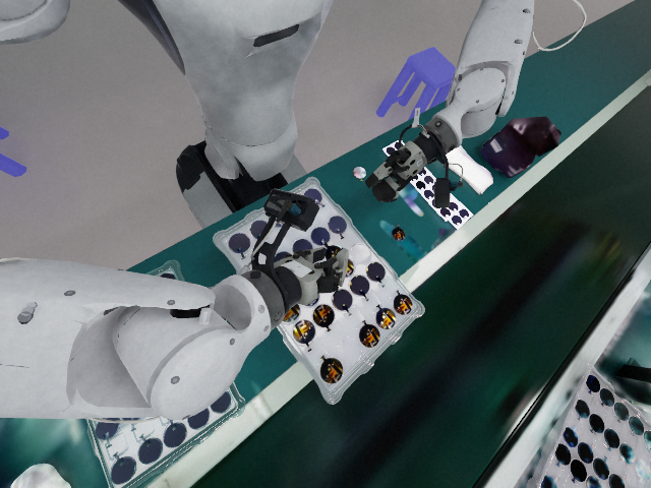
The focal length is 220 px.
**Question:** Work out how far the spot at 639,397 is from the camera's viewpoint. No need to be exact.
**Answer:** 61 centimetres.

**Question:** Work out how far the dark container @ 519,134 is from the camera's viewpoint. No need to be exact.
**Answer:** 75 centimetres.

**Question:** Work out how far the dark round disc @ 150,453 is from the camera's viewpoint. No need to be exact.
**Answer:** 47 centimetres.

